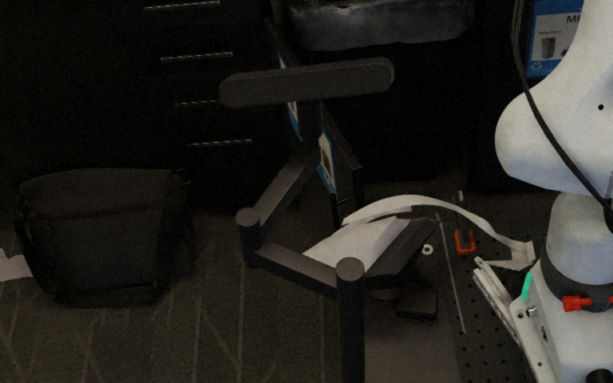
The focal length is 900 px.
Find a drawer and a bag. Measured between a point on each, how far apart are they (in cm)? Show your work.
Drawer: pixel (152, 61), depth ≈ 195.9 cm
Bag: pixel (147, 227), depth ≈ 220.8 cm
Offset in the image plane ≈ 37.8 cm
Depth offset = 220.8 - 195.9 = 24.9 cm
Total distance = √(offset in the image plane² + depth offset²) = √(37.8² + 24.9²) = 45.3 cm
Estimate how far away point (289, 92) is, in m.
0.891
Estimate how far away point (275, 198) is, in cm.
91.3
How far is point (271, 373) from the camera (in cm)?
210.9
